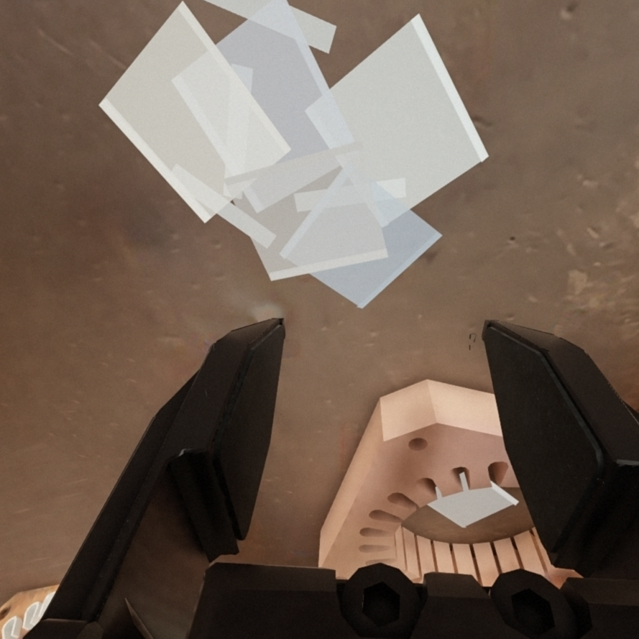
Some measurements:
Work out how far the insulator sheet near column 325, row 221 is from the camera's viewpoint. I need it in cm. Answer: The camera is 11.1 cm from the insulator sheet near column 325, row 221.
Which is closer to the camera if you compare point column 379, row 430 and point column 151, row 497? Answer: Should be point column 151, row 497.
Distance of point column 418, row 403 relative to the insulator sheet near column 325, row 221, in cm? Answer: Approximately 7.4 cm.
Estimate the camera's range to point column 418, row 403. I need it in cm. Answer: The camera is 14.4 cm from point column 418, row 403.
